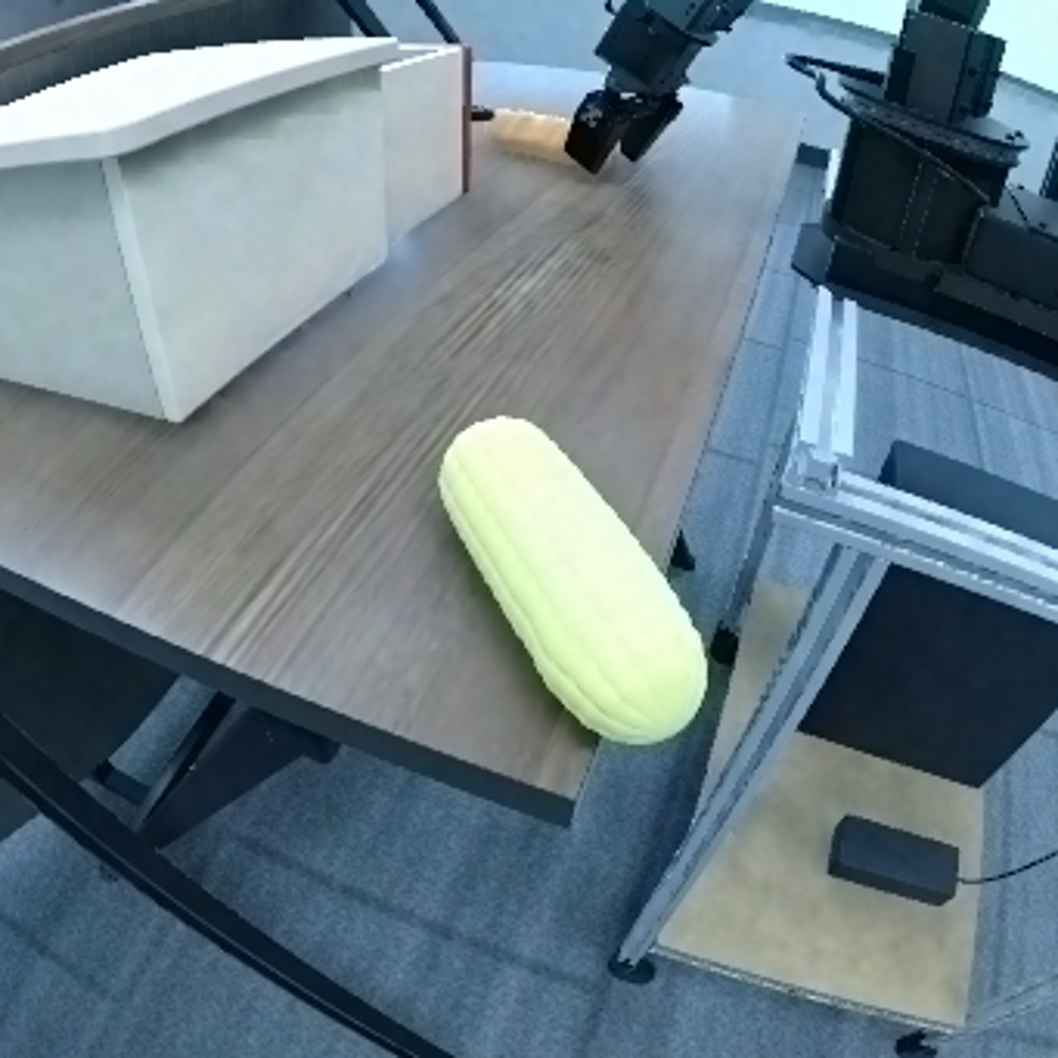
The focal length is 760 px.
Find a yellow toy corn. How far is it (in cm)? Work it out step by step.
Pixel: (575, 584)
Edges: (509, 617), (638, 542)
Size in the image = sqrt((638 - 509)^2 + (617 - 542)^2) = 149 px
Real size ≈ 3.2 cm
Distance from the camera = focal length * real size / size in the image = 760 * 3.2 / 149 = 16.3 cm
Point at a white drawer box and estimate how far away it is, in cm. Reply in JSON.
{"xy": [206, 156], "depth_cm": 18.9}
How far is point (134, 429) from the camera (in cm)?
23.3
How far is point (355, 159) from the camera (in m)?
0.259
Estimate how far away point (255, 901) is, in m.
0.832
